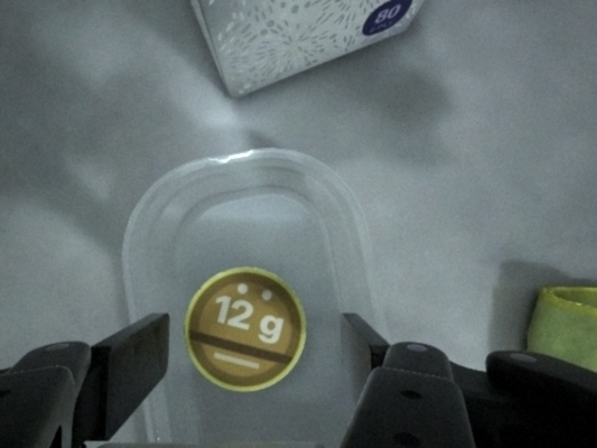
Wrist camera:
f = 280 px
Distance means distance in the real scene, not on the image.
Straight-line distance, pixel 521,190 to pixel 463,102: 6.2 cm.
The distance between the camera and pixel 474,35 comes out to 17.7 cm.
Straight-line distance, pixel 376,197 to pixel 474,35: 11.6 cm.
